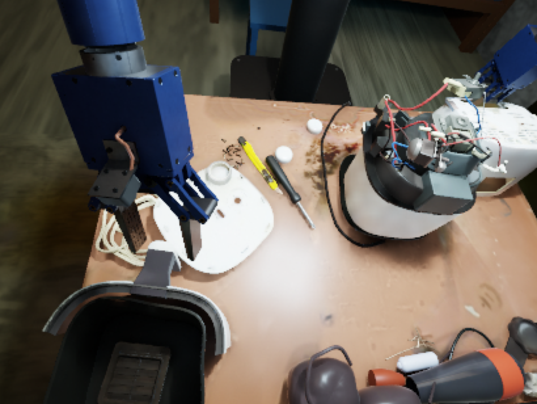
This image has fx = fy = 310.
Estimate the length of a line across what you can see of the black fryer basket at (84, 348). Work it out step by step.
Physical size ≈ 21.3 cm
Edge pixels: (43, 331), (229, 331)
Size in pixels = 229 - 43 = 186 px
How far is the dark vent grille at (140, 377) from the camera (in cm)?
42.2
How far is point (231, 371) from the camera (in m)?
0.448
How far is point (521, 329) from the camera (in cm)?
54.1
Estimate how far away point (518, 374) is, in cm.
45.5
